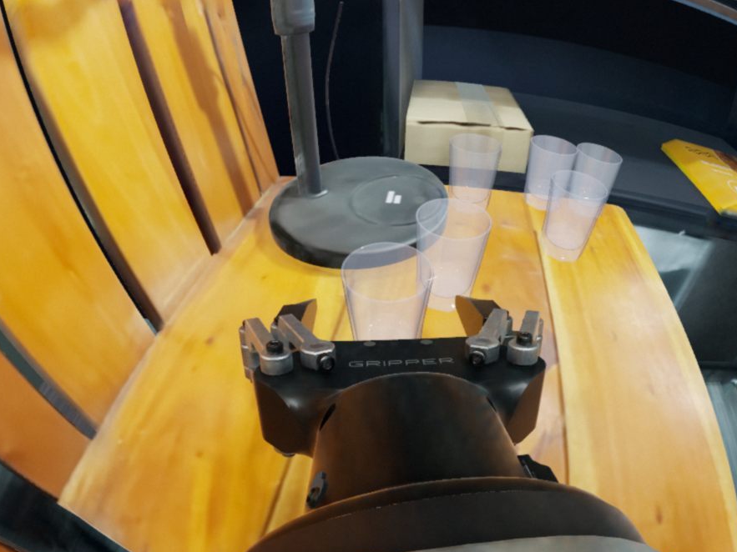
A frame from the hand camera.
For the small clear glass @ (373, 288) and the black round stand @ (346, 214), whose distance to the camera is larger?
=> black round stand
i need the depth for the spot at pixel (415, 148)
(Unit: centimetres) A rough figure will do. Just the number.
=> 47
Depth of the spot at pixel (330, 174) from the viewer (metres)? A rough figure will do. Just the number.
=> 0.40
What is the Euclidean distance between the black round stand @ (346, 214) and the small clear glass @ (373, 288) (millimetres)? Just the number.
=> 112
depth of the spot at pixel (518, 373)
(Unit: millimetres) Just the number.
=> 112
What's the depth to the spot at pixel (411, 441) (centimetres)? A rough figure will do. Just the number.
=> 7
